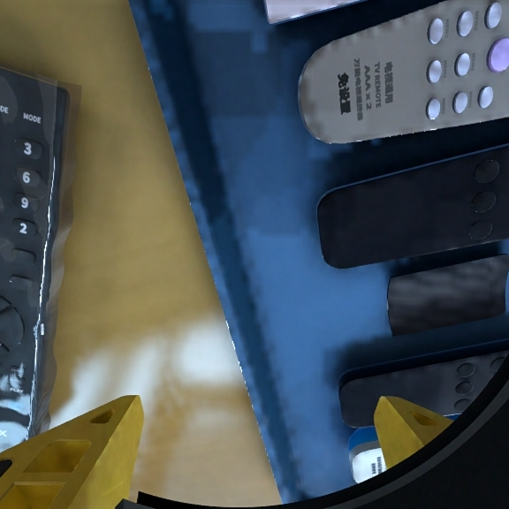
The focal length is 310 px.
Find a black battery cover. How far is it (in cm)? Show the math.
Pixel: (444, 305)
Endpoints: (387, 307), (506, 283)
Size in the image = √((506 − 387)² + (307 − 283)²) = 121 px
Real size ≈ 5.8 cm
Depth = focal length × real size ÷ size in the image = 310 × 5.8 ÷ 121 = 14.9 cm
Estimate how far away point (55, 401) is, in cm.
19.3
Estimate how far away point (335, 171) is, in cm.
13.5
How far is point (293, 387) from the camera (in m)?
0.188
